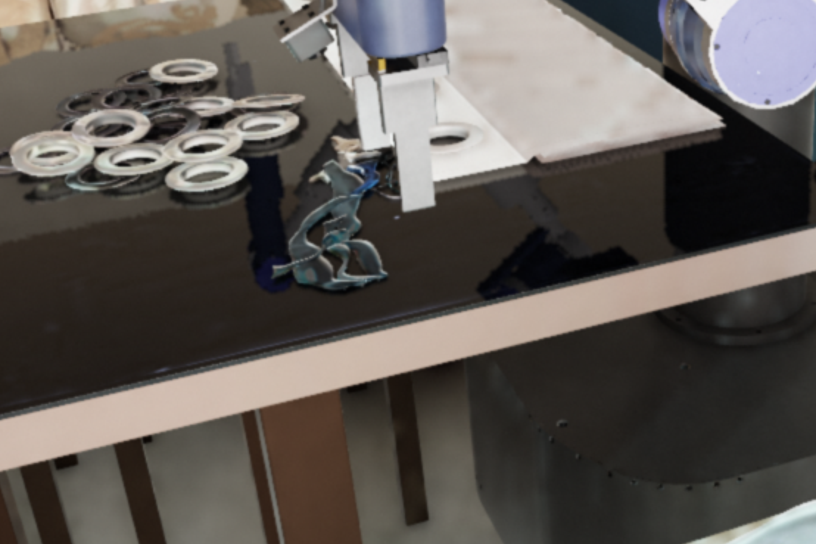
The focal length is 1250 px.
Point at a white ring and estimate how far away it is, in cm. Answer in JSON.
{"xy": [211, 71], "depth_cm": 123.5}
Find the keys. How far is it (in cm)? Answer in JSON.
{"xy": [351, 190], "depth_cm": 97.4}
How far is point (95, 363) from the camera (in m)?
0.773
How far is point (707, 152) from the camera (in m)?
0.996
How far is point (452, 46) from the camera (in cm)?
125.2
